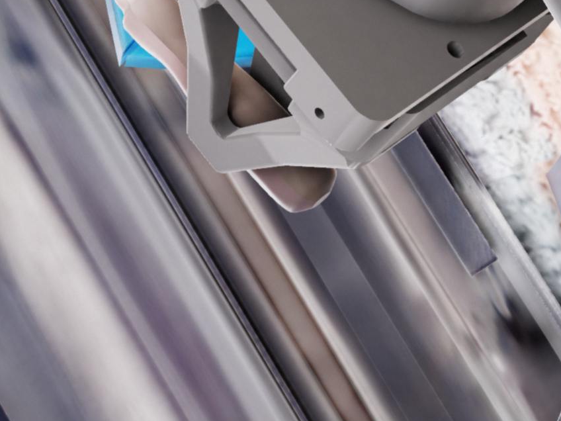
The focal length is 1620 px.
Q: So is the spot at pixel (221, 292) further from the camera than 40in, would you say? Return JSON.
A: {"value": false}
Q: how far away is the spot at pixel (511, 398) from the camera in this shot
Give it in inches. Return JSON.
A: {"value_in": 21.1}
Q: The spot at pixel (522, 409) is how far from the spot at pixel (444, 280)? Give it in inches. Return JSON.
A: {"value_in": 2.0}
